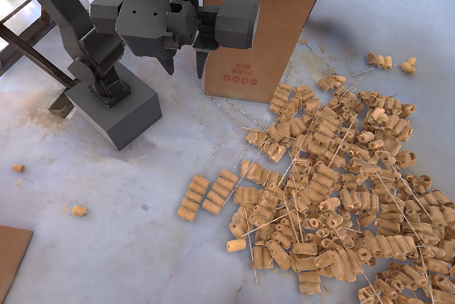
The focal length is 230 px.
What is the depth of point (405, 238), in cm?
45.6
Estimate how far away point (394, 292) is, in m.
0.425
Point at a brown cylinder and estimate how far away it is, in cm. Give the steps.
Pixel: (371, 56)
Edge pixels: (367, 58), (395, 65)
Size in pixels = sqrt((395 - 367)^2 + (65 - 58)^2) = 29 px
True size ≈ 9.6 cm
Depth = focal length * true size / size in pixels = 230 * 9.6 / 29 = 76.1 cm
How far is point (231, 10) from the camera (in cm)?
23.9
